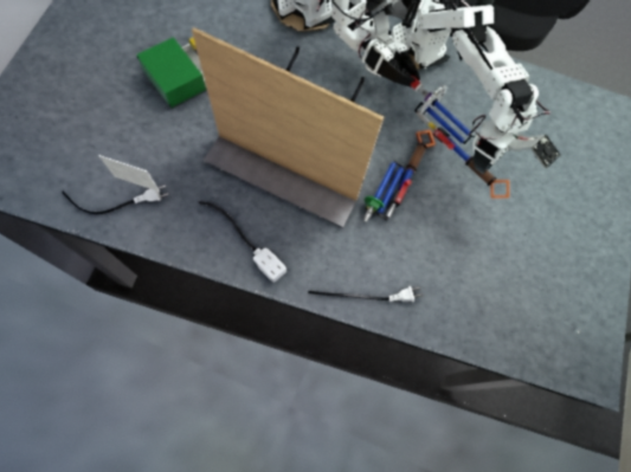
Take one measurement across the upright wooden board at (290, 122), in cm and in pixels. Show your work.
Real size: about 25.9 cm
Opposite edges: (204, 82), (369, 160)
Size in the image = sqrt((369 - 204)^2 + (160 - 82)^2) = 183 px
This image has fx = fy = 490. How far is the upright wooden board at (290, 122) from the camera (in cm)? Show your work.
Depth = focal length * real size / size in the image = 490 * 25.9 / 183 = 69.3 cm
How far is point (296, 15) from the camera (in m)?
0.93
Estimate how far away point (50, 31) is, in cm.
86.4
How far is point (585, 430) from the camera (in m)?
1.50
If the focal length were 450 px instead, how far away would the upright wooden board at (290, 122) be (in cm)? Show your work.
Depth = focal length * real size / size in the image = 450 * 25.9 / 183 = 63.7 cm
